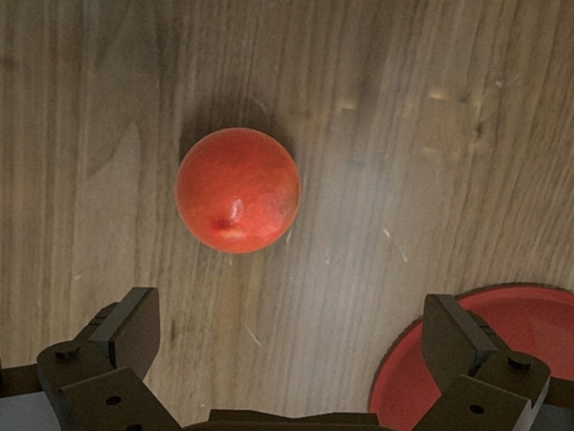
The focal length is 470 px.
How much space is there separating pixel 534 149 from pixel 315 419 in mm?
214

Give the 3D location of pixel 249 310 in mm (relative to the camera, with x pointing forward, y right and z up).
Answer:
(269, -22, -54)

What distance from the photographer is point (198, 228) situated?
0.667 feet

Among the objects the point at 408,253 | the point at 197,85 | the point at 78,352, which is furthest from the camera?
the point at 408,253

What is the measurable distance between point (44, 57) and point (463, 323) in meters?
0.228

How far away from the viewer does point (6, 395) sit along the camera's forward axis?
0.095m

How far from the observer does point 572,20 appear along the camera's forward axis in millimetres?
229

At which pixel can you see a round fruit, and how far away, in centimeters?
(254, 204), 19.4 centimeters

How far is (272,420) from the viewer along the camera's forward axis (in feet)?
0.279

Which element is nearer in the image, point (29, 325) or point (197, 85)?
point (197, 85)

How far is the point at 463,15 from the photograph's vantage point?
0.229 m

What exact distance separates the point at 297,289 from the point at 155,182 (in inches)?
3.85

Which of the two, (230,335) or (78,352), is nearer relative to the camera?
(78,352)

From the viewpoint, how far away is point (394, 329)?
0.892 ft

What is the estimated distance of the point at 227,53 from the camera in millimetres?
234

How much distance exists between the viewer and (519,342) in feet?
0.802

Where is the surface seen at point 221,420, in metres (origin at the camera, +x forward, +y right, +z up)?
(0.085, -0.012, -0.037)
